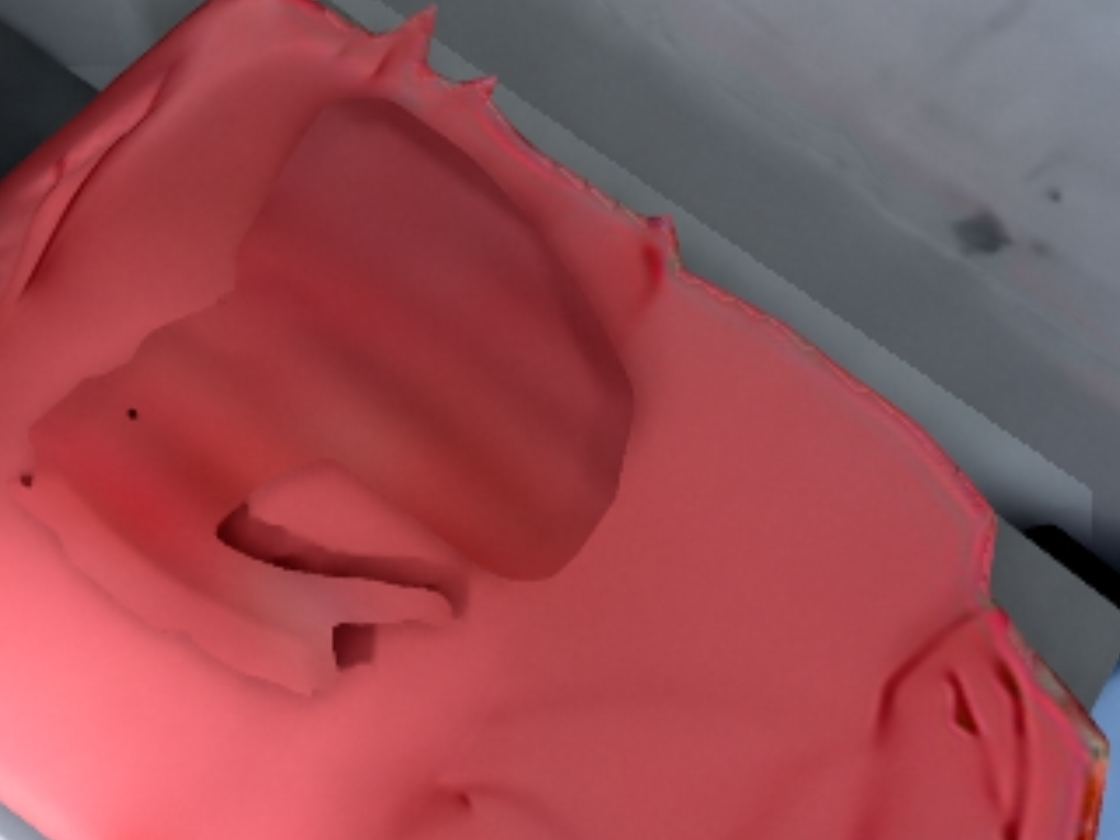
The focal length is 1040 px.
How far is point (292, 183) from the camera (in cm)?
47.9
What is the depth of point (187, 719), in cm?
45.1
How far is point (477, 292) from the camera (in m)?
0.480
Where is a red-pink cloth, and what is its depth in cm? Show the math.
Position in the image: (463, 330)
Edge pixels: (211, 304), (509, 580)
Size in the image = √((509 - 211)² + (580 - 304)²) = 406 px
Real size ≈ 18.0 cm
Depth = focal length · real size / size in the image = 1040 · 18.0 / 406 = 46.1 cm
